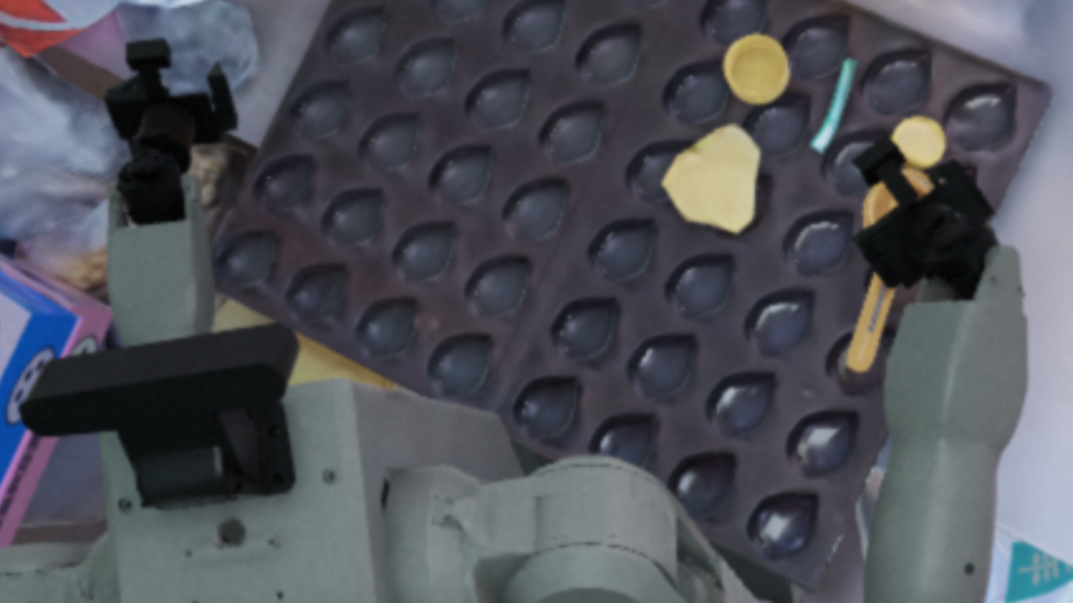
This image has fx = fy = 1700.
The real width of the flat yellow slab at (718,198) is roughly 0.4 feet.
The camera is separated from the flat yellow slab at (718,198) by 6.1 feet.
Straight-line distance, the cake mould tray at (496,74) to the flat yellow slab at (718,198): 1.0 feet.
